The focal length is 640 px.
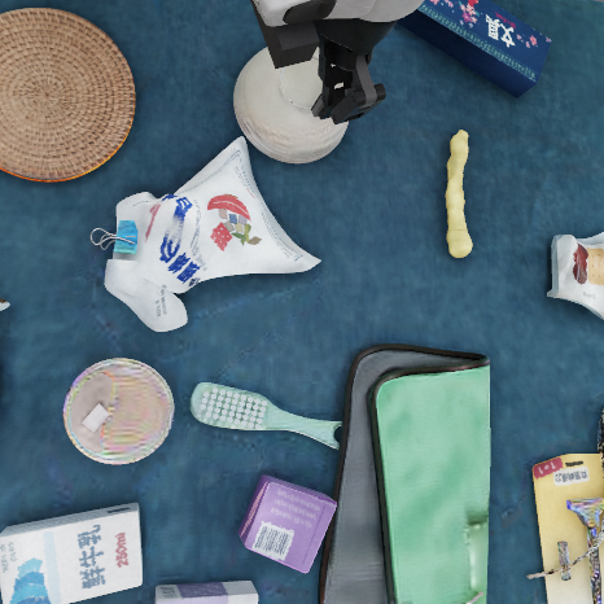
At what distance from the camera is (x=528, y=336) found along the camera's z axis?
685 millimetres

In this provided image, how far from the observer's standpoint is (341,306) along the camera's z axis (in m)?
0.641

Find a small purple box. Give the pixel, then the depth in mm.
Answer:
(272, 515), 554 mm

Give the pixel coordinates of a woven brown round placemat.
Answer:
[18,68]

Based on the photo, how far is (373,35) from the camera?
17.67 inches

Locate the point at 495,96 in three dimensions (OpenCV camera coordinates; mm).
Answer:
(213, -225, 707)

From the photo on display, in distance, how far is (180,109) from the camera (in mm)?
627

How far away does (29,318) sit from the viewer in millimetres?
576

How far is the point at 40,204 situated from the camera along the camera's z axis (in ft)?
1.933

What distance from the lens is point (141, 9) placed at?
629mm

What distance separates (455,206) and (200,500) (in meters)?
0.386

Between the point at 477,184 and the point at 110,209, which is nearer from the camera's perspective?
the point at 110,209

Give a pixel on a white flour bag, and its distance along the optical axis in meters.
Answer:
(208, 218), 0.561 meters

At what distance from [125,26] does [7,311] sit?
0.936 feet

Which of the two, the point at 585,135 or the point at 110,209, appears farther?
the point at 585,135

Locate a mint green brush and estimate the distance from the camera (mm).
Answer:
(246, 411), 588 mm

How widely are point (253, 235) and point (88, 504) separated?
28.0 centimetres

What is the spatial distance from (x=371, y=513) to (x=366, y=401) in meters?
0.111

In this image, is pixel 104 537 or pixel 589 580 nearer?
pixel 104 537

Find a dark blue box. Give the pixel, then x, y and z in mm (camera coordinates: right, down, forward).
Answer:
(491, 47), at (196, -261, 667)

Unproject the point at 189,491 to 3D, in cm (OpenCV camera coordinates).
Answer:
(-10.3, 17.6, 58.8)

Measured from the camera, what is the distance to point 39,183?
591mm
